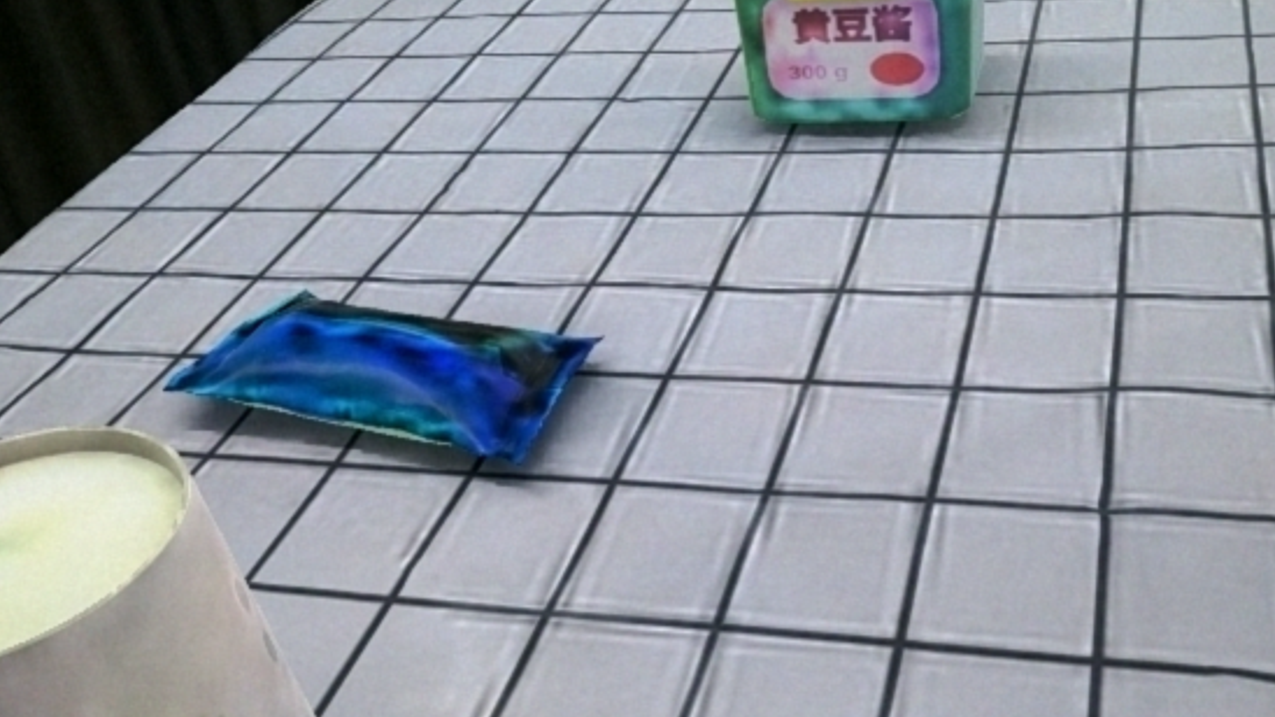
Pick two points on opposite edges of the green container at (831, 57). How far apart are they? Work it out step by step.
True size ≈ 8.2 cm
Opposite edges: (742, 57), (983, 37)
Size in pixels = √((983 − 742)² + (57 − 37)²) = 242 px
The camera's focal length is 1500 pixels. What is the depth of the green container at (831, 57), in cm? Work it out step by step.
Distance from the camera = focal length × true size ÷ size in pixels = 1500 × 8.2 ÷ 242 = 50.8 cm
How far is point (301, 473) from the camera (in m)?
0.38
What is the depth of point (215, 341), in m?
0.45
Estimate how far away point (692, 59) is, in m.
0.59
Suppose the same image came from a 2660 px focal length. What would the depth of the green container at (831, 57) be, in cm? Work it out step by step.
Distance from the camera = focal length × true size ÷ size in pixels = 2660 × 8.2 ÷ 242 = 90.1 cm
